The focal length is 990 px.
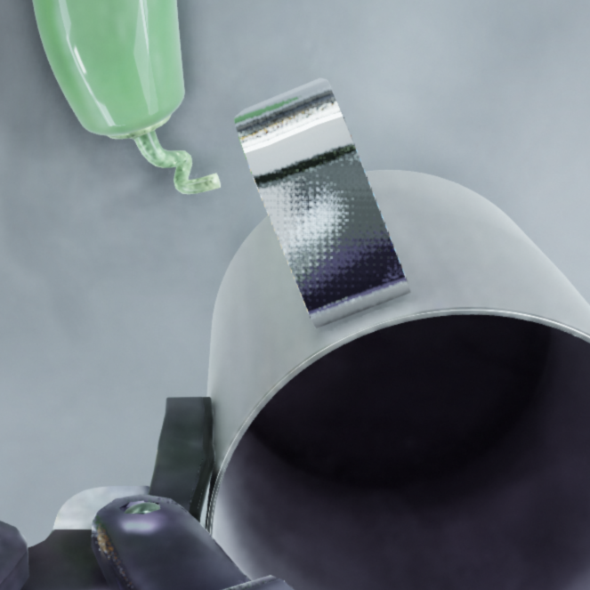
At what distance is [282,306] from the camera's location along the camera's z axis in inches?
5.86

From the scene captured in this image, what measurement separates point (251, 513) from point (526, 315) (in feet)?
0.256

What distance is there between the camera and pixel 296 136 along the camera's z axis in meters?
0.124

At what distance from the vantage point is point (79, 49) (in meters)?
0.205

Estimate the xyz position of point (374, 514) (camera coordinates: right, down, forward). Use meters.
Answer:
(0.017, 0.047, 0.211)

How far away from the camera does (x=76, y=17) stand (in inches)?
7.94

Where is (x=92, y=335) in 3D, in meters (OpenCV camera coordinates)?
(-0.052, 0.010, 0.253)

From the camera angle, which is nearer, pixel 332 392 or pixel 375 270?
pixel 375 270

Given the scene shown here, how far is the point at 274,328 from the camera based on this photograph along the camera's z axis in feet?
0.472

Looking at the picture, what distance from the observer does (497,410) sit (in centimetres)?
22.2

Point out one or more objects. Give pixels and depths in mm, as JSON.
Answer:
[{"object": "small green chilli pepper", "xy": [123, 83], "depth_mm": 208}]

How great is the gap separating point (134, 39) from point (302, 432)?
9.3 cm

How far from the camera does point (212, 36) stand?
0.231 m

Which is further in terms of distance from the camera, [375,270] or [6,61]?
[6,61]

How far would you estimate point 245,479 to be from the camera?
7.57 inches

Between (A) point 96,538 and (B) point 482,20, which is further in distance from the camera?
(B) point 482,20

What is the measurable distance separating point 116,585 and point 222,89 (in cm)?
15.2

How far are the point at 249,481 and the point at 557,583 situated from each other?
60mm
